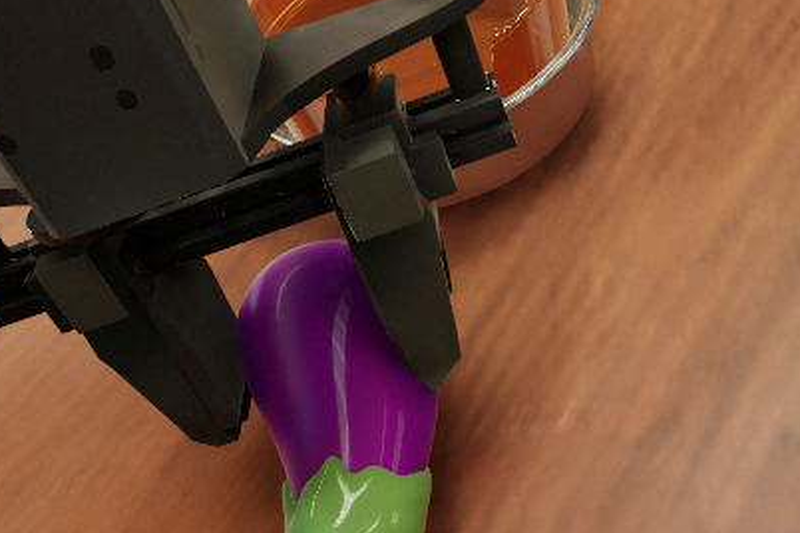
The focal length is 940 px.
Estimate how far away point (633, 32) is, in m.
0.266
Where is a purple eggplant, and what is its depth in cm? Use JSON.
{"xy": [379, 484], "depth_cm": 15.9}
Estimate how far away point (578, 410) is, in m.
0.191
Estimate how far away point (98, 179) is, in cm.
12.0
